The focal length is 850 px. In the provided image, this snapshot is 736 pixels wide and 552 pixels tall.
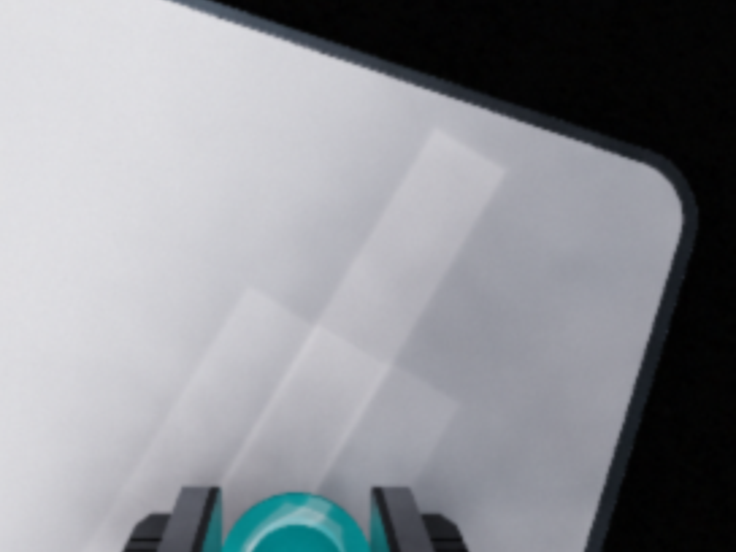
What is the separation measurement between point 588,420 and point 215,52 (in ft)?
0.35

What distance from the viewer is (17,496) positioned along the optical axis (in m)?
0.16

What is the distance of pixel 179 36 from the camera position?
6.92 inches

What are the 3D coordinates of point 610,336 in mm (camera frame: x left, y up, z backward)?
(-49, -12, -175)

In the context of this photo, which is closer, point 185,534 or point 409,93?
point 185,534

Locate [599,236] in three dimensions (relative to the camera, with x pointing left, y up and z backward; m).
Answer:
(-0.047, 0.008, -0.177)

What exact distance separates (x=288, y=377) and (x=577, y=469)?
0.06 m

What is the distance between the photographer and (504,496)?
0.17 metres

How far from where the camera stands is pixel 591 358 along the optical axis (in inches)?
6.85

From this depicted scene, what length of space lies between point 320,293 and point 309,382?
1.8 cm

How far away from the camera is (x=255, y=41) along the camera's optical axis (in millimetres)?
177

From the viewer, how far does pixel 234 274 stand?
170 mm

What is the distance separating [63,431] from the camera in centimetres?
16.3

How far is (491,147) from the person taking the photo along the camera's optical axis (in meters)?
0.18

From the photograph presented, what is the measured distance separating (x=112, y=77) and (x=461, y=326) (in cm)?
8.8

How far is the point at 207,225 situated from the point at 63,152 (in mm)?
33

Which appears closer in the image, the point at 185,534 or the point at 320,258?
the point at 185,534

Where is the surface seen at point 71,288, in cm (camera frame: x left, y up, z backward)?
(6.0, -0.2, -16.7)

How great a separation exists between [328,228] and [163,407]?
0.05m

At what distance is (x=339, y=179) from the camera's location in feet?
0.57
